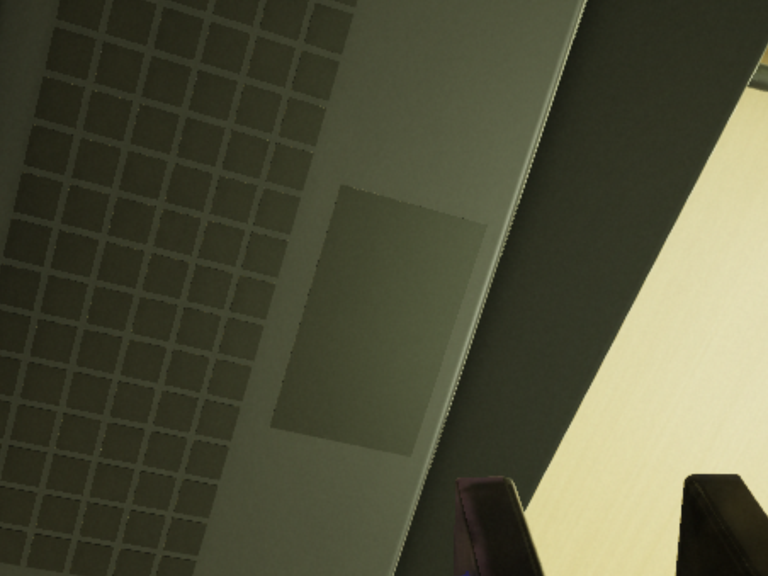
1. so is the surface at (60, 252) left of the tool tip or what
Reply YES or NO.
YES
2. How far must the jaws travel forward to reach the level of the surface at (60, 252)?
32.2 centimetres
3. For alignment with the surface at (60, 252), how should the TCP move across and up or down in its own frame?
15.4 centimetres left / 2.5 centimetres down
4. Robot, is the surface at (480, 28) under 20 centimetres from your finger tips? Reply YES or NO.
NO
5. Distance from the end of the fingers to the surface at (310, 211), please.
35.2 centimetres
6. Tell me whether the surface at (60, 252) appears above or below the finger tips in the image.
above
